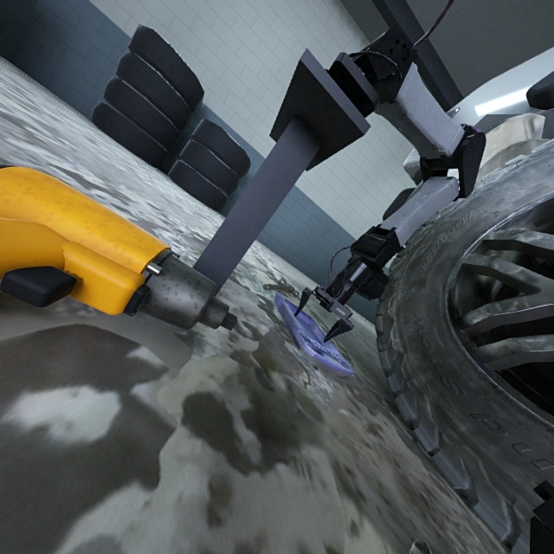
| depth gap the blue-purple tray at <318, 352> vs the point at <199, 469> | 25.2 cm |
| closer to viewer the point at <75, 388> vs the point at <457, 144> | the point at <75, 388> |
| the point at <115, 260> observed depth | 15.7 cm |
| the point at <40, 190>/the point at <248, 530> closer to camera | the point at <248, 530> |
